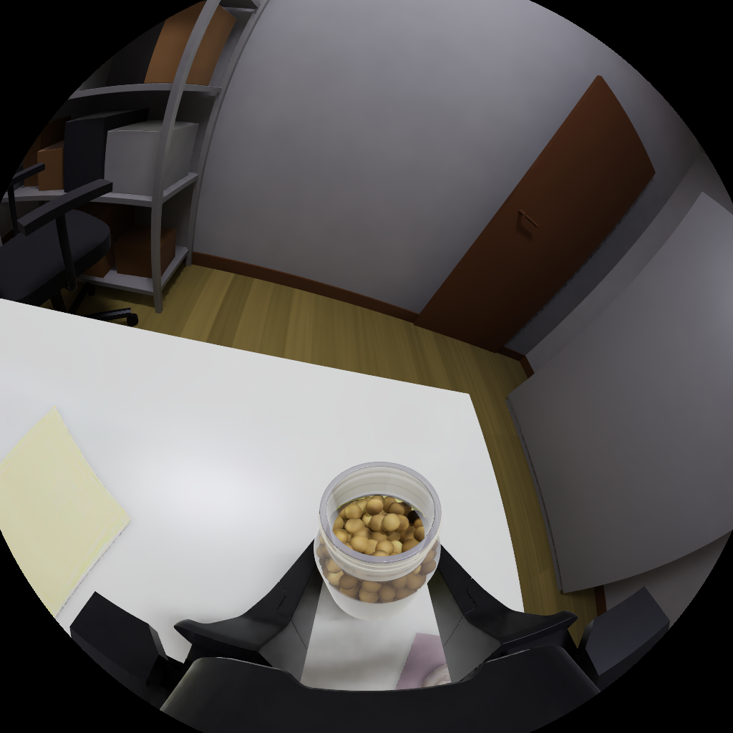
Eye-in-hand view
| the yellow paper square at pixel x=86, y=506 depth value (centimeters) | 10.1 |
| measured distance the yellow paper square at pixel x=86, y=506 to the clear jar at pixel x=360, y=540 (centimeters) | 19.6 |
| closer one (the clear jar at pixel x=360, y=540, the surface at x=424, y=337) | clear jar at pixel x=360, y=540 |
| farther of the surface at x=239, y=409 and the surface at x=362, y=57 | surface at x=362, y=57 |
